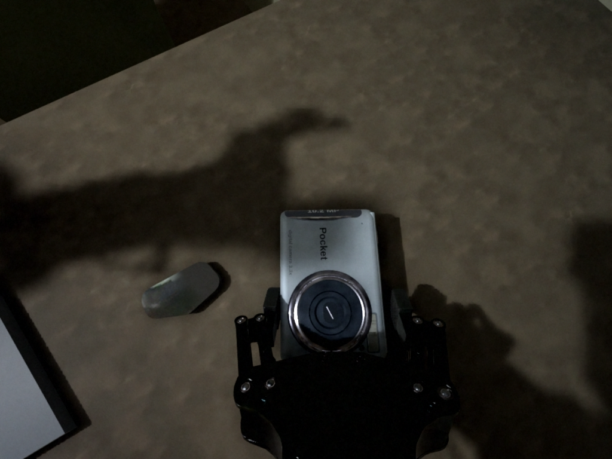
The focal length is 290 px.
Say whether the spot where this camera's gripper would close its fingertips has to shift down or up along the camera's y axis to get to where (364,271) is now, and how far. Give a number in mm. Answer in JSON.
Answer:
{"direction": "up", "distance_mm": 19}

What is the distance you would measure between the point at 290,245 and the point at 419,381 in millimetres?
100

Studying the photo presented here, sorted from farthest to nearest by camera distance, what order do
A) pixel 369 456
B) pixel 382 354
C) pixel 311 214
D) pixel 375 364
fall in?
pixel 311 214
pixel 382 354
pixel 375 364
pixel 369 456

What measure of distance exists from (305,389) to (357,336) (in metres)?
0.06

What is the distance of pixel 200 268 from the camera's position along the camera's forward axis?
0.20 metres

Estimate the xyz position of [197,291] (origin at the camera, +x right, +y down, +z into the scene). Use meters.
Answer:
(-0.074, 0.043, 0.194)

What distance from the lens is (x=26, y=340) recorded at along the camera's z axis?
18.9cm

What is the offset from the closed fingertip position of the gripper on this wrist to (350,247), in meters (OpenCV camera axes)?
(0.010, -0.034, 0.003)

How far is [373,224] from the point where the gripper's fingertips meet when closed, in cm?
5.5

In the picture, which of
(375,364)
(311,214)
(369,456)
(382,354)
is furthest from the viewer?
(311,214)

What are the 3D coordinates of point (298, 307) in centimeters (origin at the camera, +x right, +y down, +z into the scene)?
(-0.4, 4.6, 16.8)

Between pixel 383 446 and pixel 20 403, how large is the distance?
21.5cm

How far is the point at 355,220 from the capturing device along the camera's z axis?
18.7 centimetres

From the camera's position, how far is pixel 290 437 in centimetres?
9.9

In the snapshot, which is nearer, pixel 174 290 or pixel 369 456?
pixel 369 456

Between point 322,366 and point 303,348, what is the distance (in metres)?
0.04

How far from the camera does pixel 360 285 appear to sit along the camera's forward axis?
17.4 centimetres

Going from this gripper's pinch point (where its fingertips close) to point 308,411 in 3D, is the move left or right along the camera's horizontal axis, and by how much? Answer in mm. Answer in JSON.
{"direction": "left", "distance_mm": 17}

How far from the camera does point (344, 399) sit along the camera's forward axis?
0.364 ft

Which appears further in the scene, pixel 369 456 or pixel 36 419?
pixel 36 419

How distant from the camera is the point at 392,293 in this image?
17.6 cm

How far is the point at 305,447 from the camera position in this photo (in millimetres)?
97

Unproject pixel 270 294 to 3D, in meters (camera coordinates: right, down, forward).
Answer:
(-0.022, 0.040, 0.173)

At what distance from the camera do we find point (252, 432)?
116 mm

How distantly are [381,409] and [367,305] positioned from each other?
68mm

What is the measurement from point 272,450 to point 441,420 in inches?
2.61

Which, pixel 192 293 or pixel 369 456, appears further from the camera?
pixel 192 293
